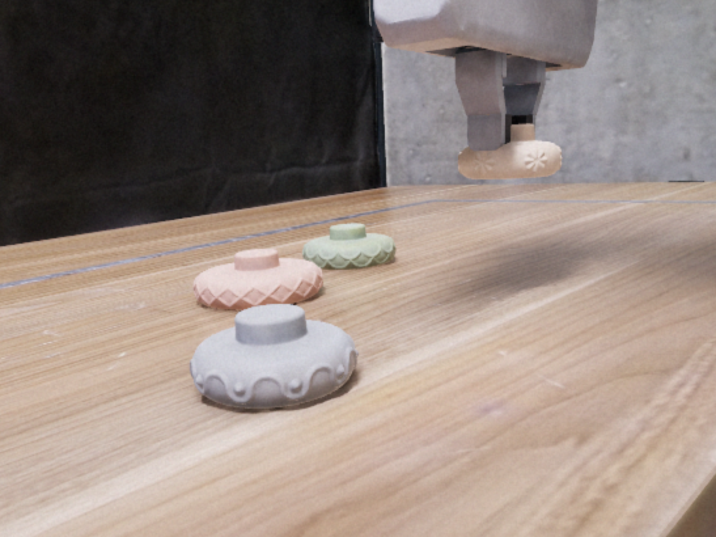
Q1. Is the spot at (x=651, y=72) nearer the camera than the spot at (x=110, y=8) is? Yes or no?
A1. no

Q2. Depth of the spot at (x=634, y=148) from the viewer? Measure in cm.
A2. 94.5

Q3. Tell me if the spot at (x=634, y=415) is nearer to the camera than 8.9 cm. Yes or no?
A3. no

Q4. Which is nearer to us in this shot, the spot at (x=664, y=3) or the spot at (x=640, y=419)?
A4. spot at (x=640, y=419)

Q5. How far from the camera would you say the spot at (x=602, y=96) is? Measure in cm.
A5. 96.1

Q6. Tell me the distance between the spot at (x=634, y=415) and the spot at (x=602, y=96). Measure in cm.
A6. 85.3

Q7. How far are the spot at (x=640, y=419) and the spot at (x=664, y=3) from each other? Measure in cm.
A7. 85.1

